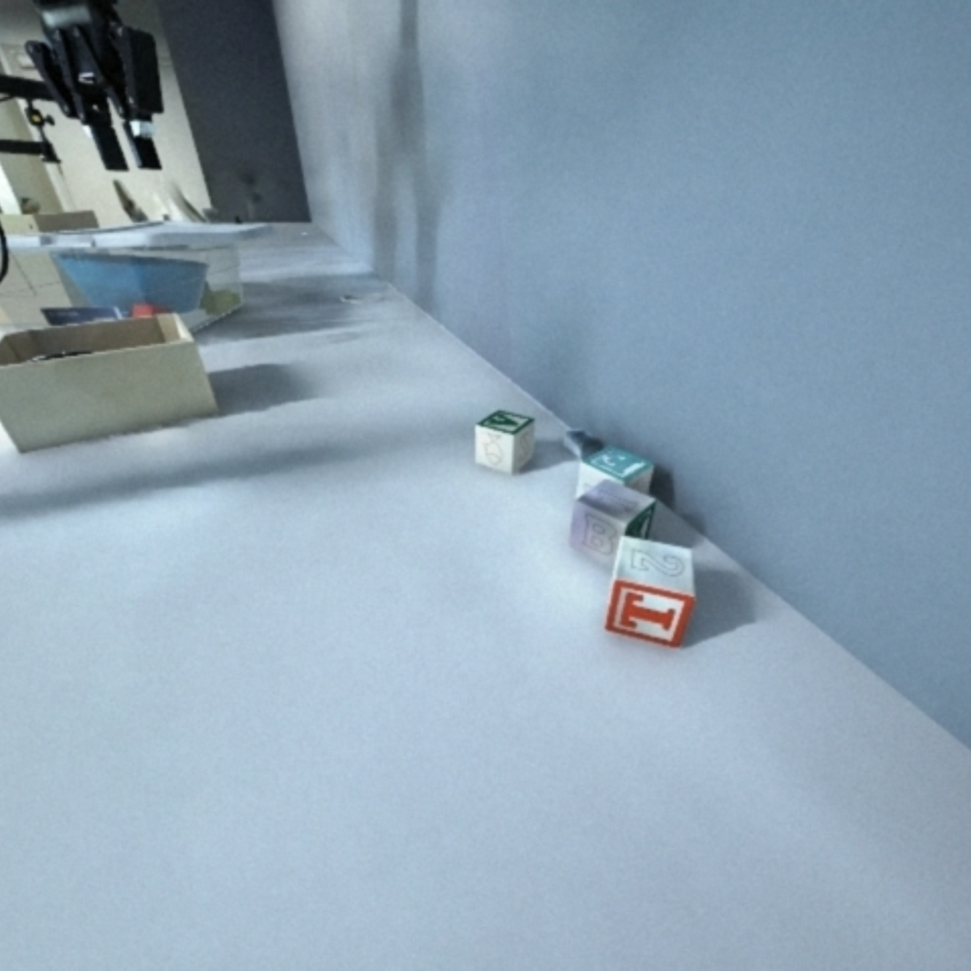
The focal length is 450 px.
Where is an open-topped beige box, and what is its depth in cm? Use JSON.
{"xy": [33, 397], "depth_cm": 32.0}
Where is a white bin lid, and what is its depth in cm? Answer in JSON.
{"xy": [63, 239], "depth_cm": 50.6}
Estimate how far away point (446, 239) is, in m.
0.571
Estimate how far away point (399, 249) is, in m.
0.836
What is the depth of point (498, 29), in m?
0.352
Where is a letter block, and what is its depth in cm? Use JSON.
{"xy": [494, 450], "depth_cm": 30.2}
